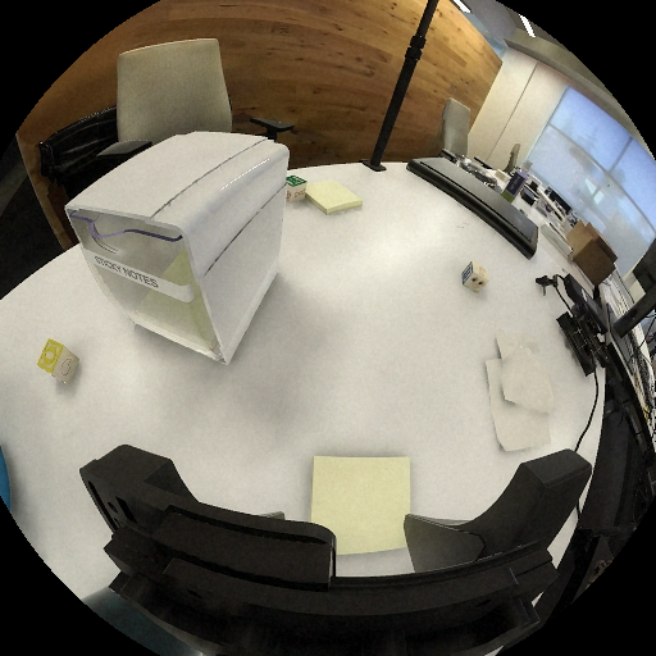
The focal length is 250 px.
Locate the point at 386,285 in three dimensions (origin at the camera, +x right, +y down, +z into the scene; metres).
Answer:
(0.068, -0.050, 0.288)

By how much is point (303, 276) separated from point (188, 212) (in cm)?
18.3

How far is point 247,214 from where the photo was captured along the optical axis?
13.5cm

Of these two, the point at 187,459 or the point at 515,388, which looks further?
the point at 515,388

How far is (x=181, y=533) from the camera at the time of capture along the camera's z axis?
0.087ft

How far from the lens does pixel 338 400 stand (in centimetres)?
20.4

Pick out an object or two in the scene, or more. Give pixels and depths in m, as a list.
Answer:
- black laptop (445, 177): 0.507 m
- white box (195, 264): 0.101 m

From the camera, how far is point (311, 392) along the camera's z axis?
0.203m

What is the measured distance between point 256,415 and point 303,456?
0.156 feet

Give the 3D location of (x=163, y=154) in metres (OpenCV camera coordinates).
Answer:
(-0.111, -0.117, 0.117)

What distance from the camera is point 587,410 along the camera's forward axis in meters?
0.258

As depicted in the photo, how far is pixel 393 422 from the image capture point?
203mm

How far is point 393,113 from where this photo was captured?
37.7 centimetres

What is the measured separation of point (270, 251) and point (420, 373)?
7.06 inches

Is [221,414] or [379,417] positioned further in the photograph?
[379,417]

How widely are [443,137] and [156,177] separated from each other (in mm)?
1677

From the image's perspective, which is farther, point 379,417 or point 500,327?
point 500,327

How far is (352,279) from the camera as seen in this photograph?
0.921 ft
